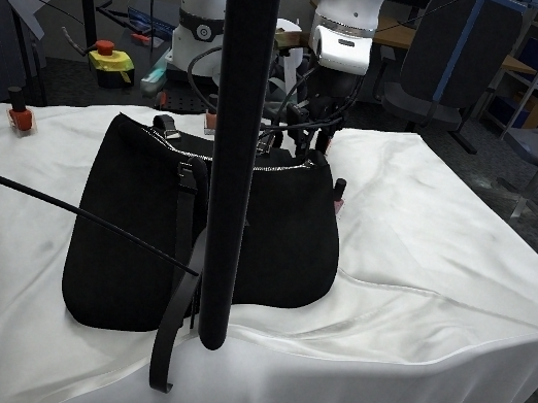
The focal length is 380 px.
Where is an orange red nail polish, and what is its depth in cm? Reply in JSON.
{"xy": [19, 124], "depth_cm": 59.5}
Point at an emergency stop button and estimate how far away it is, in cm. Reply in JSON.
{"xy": [111, 69], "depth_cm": 93.5}
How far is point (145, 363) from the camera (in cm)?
33.7
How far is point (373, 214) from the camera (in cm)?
68.3
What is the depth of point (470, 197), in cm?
81.8
